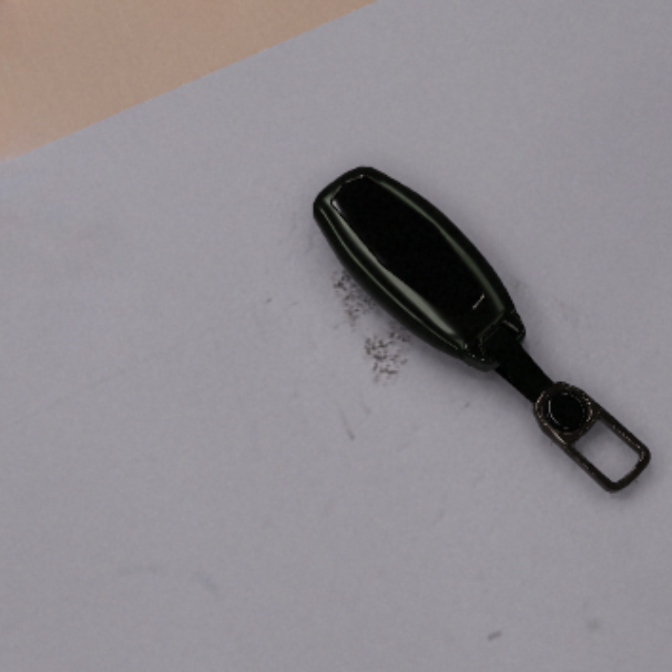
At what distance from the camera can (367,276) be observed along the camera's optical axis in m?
0.339

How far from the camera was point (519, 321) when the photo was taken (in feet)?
1.078

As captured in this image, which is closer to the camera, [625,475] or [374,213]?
[625,475]

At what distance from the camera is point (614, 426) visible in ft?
1.036

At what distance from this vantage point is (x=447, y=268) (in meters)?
0.335

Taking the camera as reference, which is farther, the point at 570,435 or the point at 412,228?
the point at 412,228

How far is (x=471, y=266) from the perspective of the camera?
33.6cm

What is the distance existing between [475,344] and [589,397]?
1.69 inches

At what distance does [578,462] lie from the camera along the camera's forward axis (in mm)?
313

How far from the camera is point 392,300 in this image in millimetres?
335

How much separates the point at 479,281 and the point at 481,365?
0.100ft

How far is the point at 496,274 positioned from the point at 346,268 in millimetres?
55

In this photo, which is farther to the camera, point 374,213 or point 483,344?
point 374,213

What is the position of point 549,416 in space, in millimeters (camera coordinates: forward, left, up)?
(318, -73, -28)

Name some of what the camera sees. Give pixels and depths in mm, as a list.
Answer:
- dark car key fob [447, 287]: 332 mm

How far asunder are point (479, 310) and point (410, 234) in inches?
1.52

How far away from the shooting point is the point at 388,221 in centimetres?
34.6

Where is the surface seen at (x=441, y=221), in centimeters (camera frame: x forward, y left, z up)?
(34.5, -3.9, 4.2)
